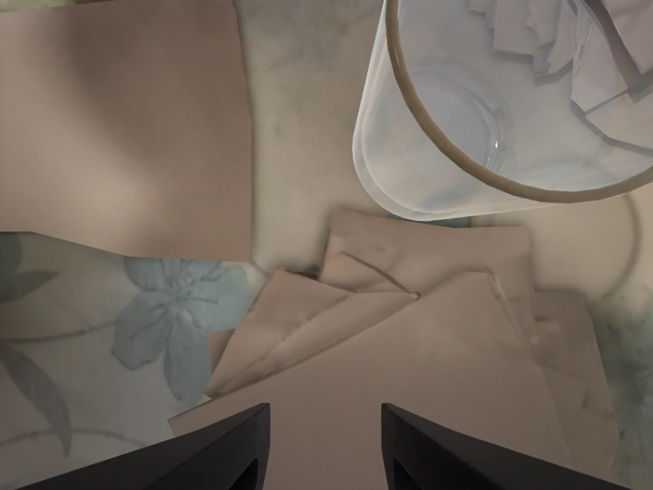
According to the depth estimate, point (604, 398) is 158 mm from the camera.
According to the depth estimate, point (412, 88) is 62 mm from the camera.
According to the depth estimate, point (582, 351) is 157 mm from the camera.
